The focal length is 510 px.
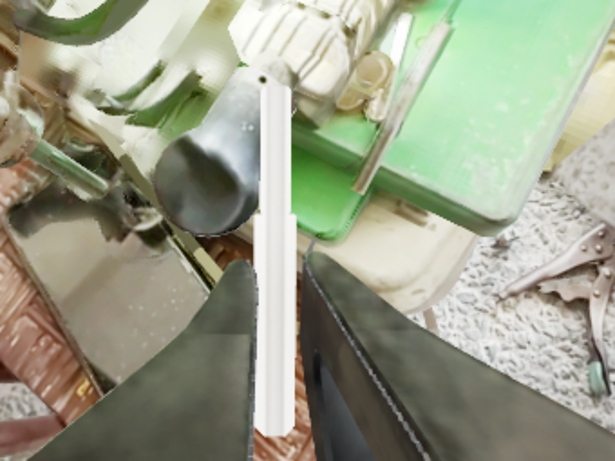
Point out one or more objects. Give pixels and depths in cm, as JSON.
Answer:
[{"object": "white stepped rod", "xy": [268, 239], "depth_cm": 9.6}, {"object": "thin metal rod", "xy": [429, 60], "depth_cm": 20.2}]

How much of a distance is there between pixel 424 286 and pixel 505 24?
0.112m

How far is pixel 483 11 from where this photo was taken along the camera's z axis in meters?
0.207

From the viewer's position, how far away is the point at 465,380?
4.9 cm

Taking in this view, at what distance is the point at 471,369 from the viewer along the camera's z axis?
2.02 inches

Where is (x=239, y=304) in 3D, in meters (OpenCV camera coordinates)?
(-0.010, 0.010, 0.069)

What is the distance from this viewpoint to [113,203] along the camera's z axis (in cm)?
28.8

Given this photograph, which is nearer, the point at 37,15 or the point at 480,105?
the point at 37,15

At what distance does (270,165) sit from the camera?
94 millimetres

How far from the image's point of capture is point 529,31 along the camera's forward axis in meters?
0.204

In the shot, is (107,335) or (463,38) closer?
(463,38)

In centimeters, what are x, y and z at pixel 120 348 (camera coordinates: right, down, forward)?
(-10.3, 6.2, 27.2)

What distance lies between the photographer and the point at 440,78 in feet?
0.666

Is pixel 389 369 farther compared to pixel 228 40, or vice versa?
pixel 228 40

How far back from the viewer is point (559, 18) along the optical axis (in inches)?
8.03

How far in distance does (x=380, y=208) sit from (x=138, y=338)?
5.70 inches

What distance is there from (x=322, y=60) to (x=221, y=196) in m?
0.052

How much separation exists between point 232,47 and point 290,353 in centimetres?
20.8
